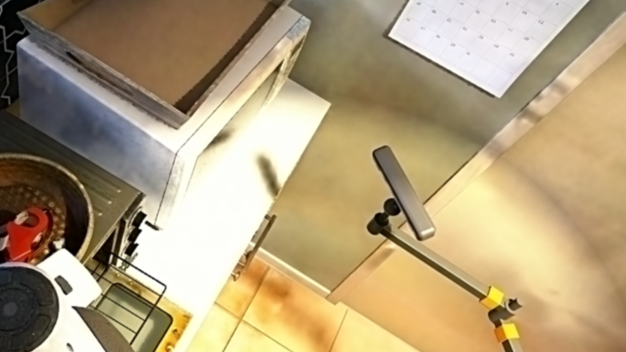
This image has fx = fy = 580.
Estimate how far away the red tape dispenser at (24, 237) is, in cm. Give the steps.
True size ≈ 9.0 cm
Opposite edges: (5, 255), (50, 213)
Size in the image = √((50 − 5)² + (255 − 213)²) = 62 px
Depth = focal length × true size / size in the image = 580 × 9.0 / 62 = 84.2 cm
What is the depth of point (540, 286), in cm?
177.2
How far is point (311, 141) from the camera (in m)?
1.80
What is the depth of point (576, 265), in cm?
164.9
